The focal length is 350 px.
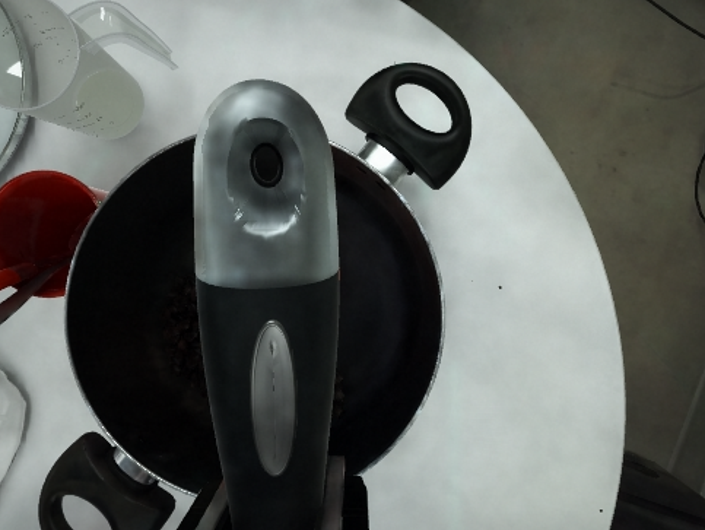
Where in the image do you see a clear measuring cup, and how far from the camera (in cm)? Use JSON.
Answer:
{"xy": [59, 89], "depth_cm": 31.4}

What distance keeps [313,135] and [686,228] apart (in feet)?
4.553

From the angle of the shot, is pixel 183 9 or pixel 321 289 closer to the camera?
pixel 321 289

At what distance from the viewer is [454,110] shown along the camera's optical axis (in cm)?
21.1

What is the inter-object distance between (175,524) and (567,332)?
412mm

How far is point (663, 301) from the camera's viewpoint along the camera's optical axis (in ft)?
3.371

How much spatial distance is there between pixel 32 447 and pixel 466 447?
414mm

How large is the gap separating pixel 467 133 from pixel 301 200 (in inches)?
7.18

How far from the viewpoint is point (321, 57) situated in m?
0.322

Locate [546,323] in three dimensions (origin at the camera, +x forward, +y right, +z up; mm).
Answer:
(321, 181, -54)

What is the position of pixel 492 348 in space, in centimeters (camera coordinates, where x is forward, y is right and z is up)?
(32.4, 13.1, -7.7)

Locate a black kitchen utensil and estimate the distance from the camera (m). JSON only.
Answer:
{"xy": [257, 235], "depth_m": 0.064}

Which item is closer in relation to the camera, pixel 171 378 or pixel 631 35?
pixel 171 378

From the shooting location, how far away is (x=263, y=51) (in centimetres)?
32.4

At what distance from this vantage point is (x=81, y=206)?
0.316 meters

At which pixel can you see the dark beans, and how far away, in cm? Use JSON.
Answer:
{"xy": [191, 356], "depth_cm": 30.7}

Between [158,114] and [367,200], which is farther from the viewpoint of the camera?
[158,114]

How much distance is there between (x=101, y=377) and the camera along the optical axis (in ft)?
0.799

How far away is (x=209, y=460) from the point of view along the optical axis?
0.846ft

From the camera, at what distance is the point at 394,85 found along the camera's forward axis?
0.214 m
